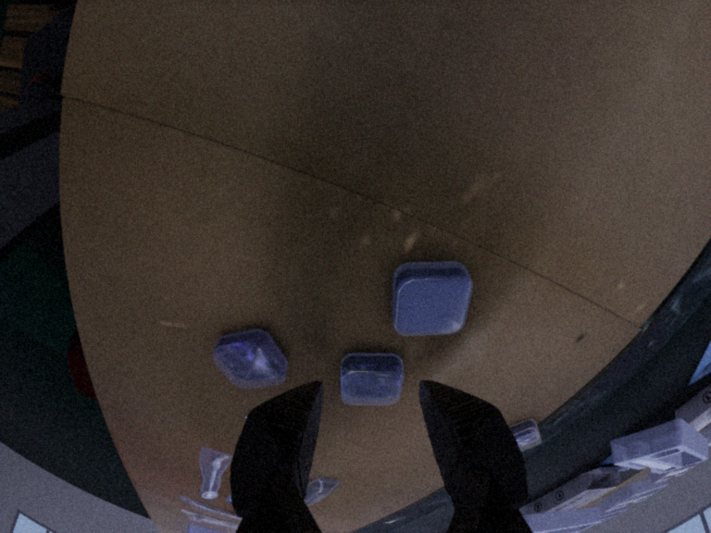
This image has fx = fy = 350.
The box @ (560,497) is more remote from the camera than the small case @ (431,300) by twenty-three centimetres.
From the viewpoint of this photo, the empty tray @ (650,446) is twenty-five centimetres away.
Looking at the spot at pixel (118,323) and the dental mirror @ (216,462), the camera sits closer to the spot at pixel (118,323).
Checking the spot at pixel (287,6) against the spot at pixel (216,411), the farther from the camera turns out to be the spot at pixel (216,411).
Seen from the camera, the spot at pixel (330,98) lies at a depth of twelve centimetres.
